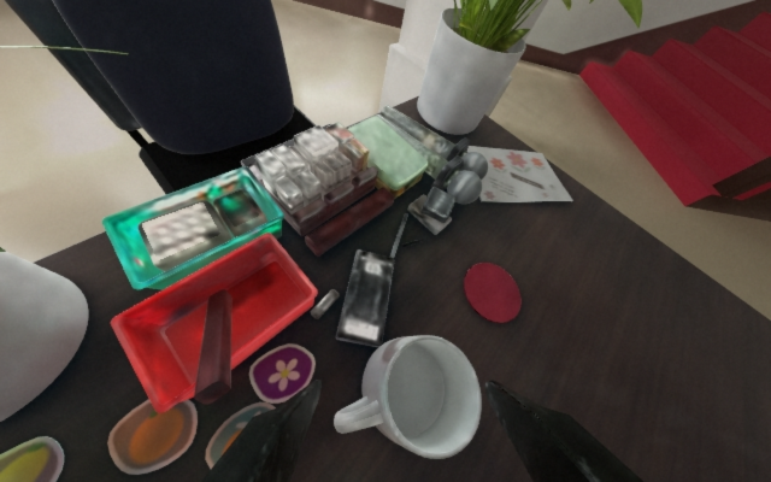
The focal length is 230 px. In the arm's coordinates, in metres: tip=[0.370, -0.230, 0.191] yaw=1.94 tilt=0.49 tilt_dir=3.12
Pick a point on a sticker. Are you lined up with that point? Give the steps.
Sticker: pixel (157, 444)
Where the gripper would land: (362, 374)
Offset right in the image ≈ -0.178 m
Offset up in the image ≈ -0.052 m
Image right, in the arm's axes = (cos(yaw), sin(yaw)) = (cos(1.94), sin(1.94)) = (-0.361, 0.933)
Image up, in the arm's axes = (-sin(yaw), cos(yaw)) = (-0.933, -0.361)
Move = offset right × image right + offset up × image up = -0.178 × (-0.361, 0.933) + (-0.052) × (-0.933, -0.361) = (0.113, -0.147) m
New position = tip + move = (0.370, -0.230) + (0.113, -0.147) = (0.483, -0.377) m
Length of the move = √(0.113² + (-0.147)²) = 0.185 m
Lined up (within 0.02 m)? 0.185 ≥ 0.02, so no
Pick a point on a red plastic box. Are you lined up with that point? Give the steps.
Red plastic box: pixel (170, 342)
Where the gripper would land: (362, 374)
Offset right in the image ≈ -0.198 m
Offset up in the image ≈ 0.028 m
Image right, in the arm's axes = (cos(yaw), sin(yaw)) = (cos(1.94), sin(1.94)) = (-0.361, 0.933)
Image up, in the arm's axes = (-sin(yaw), cos(yaw)) = (-0.933, -0.361)
Move = offset right × image right + offset up × image up = -0.198 × (-0.361, 0.933) + 0.028 × (-0.933, -0.361) = (0.045, -0.195) m
New position = tip + move = (0.370, -0.230) + (0.045, -0.195) = (0.415, -0.425) m
Length of the move = √(0.045² + (-0.195)²) = 0.200 m
Lined up (within 0.02 m)? 0.200 ≥ 0.02, so no
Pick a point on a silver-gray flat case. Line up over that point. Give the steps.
Silver-gray flat case: pixel (369, 269)
Where the gripper would land: (362, 374)
Offset right in the image ≈ 0.001 m
Offset up in the image ≈ 0.119 m
Image right, in the arm's axes = (cos(yaw), sin(yaw)) = (cos(1.94), sin(1.94)) = (-0.361, 0.933)
Image up, in the arm's axes = (-sin(yaw), cos(yaw)) = (-0.933, -0.361)
Move = offset right × image right + offset up × image up = 0.001 × (-0.361, 0.933) + 0.119 × (-0.933, -0.361) = (-0.111, -0.042) m
New position = tip + move = (0.370, -0.230) + (-0.111, -0.042) = (0.259, -0.272) m
Length of the move = √((-0.111)² + (-0.042)²) = 0.119 m
Lined up to begin with (within 0.02 m)? 0.119 ≥ 0.02, so no
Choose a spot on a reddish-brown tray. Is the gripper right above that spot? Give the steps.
Reddish-brown tray: pixel (347, 194)
Where the gripper would land: (362, 374)
Offset right in the image ≈ -0.036 m
Offset up in the image ≈ 0.225 m
Image right, in the arm's axes = (cos(yaw), sin(yaw)) = (cos(1.94), sin(1.94)) = (-0.361, 0.933)
Image up, in the arm's axes = (-sin(yaw), cos(yaw)) = (-0.933, -0.361)
Move = offset right × image right + offset up × image up = -0.036 × (-0.361, 0.933) + 0.225 × (-0.933, -0.361) = (-0.197, -0.115) m
New position = tip + move = (0.370, -0.230) + (-0.197, -0.115) = (0.173, -0.345) m
Length of the move = √((-0.197)² + (-0.115)²) = 0.228 m
Lined up (within 0.02 m)? 0.228 ≥ 0.02, so no
